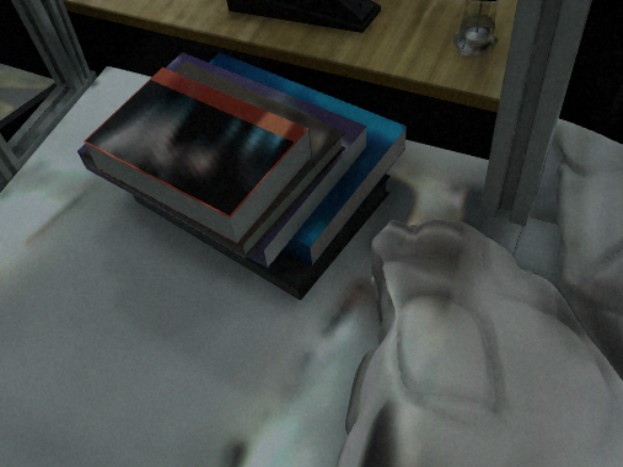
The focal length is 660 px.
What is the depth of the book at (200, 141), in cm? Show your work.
True size: about 13.1 cm
Edges: (166, 206), (226, 94)
Size in pixels = sqrt((226 - 166)^2 + (206 - 94)^2) = 127 px
Distance = focal length * true size / size in pixels = 660 * 13.1 / 127 = 68.1 cm
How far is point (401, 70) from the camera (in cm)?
82.4
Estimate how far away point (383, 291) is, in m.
0.62
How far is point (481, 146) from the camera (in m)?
1.72
